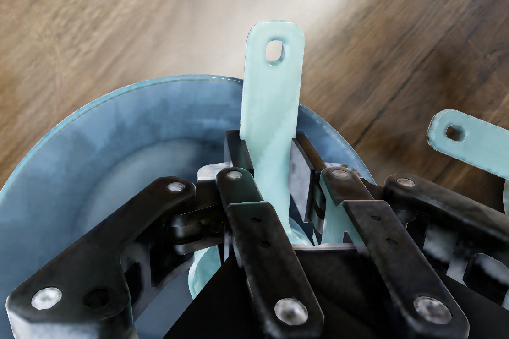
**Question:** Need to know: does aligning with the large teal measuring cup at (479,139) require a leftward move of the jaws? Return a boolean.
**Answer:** False

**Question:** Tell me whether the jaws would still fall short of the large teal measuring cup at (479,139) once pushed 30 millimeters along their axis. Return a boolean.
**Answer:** False

